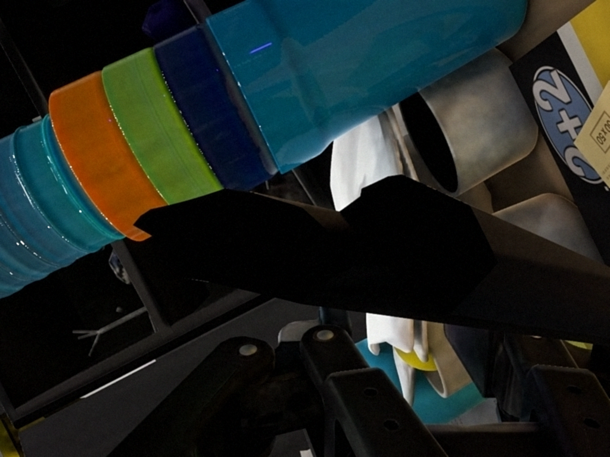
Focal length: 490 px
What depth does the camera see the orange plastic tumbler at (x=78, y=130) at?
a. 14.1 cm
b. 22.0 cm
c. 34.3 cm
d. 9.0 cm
b
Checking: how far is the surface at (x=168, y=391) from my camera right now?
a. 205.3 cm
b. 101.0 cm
b
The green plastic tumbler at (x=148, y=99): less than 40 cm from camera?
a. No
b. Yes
b
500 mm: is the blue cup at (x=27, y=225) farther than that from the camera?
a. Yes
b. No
b
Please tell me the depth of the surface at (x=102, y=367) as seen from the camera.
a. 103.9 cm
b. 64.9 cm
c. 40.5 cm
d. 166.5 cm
a
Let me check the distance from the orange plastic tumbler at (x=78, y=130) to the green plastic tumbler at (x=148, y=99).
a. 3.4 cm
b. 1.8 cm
a
